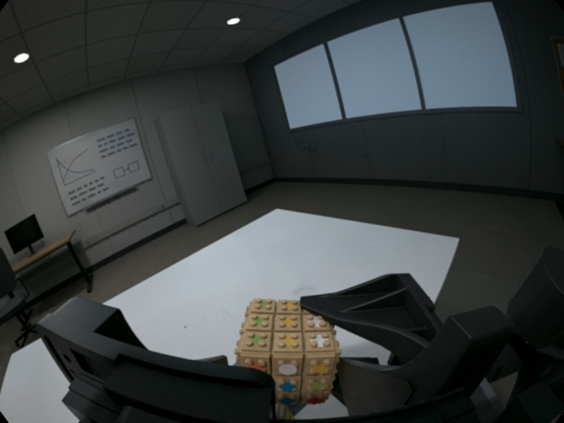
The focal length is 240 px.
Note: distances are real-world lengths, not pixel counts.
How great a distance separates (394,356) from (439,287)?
0.318 m

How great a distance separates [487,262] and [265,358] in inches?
73.95

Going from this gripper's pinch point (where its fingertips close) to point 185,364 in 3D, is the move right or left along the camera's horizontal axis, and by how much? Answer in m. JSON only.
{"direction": "left", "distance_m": 0.017}

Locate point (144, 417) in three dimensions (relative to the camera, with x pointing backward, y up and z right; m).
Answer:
(-0.021, -0.030, -0.020)

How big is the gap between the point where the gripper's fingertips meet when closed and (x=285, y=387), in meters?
0.017

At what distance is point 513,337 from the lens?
10.0cm

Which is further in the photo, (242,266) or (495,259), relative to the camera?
(495,259)

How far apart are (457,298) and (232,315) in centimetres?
135.7

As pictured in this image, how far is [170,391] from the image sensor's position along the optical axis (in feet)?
0.092

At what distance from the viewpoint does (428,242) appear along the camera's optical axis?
1.782ft

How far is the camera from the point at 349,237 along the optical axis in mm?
683

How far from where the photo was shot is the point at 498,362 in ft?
0.310

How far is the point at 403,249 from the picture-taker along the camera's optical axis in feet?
1.803

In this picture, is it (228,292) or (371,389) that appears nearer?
(371,389)

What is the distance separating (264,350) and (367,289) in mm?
90

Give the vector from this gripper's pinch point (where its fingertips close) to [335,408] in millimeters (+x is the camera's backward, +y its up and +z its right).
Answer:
(-111, -174, 73)

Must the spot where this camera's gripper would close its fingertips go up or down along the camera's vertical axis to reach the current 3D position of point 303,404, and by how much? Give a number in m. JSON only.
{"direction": "down", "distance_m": 0.178}

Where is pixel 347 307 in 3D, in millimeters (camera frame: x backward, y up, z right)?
(-156, -68, 46)

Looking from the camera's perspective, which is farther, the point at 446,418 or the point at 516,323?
the point at 516,323

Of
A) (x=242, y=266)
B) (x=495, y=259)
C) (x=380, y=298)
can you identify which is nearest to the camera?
(x=380, y=298)

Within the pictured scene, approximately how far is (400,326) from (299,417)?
0.250 meters

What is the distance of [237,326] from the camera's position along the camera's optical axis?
0.451 meters

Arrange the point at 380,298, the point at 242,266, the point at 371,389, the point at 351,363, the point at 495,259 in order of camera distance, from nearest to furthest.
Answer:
1. the point at 371,389
2. the point at 351,363
3. the point at 380,298
4. the point at 242,266
5. the point at 495,259

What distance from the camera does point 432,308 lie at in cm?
11.7

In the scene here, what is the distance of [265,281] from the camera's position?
0.586 metres

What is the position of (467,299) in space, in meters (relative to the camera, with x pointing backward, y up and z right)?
(-1.061, -0.529, 1.116)

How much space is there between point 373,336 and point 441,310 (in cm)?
138.7
